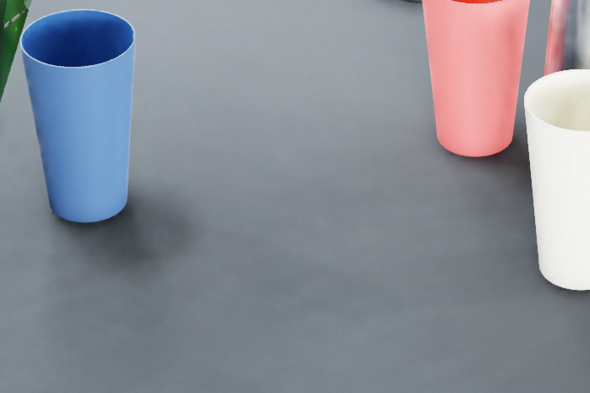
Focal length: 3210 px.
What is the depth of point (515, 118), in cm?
259.9
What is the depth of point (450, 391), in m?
2.284
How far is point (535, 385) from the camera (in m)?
2.288
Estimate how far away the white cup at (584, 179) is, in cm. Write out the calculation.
True size ~ 16.4 cm
Edges: (584, 69), (584, 289)
Apparent size = 289 - 69 = 220 px
Depth = focal length * true size / apparent size = 3210 * 16.4 / 220 = 239.3 cm
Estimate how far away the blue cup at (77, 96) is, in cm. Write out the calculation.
True size ~ 16.4 cm
Edges: (77, 9), (77, 222)
Apparent size = 222 - 9 = 213 px
Depth = focal length * true size / apparent size = 3210 * 16.4 / 213 = 247.2 cm
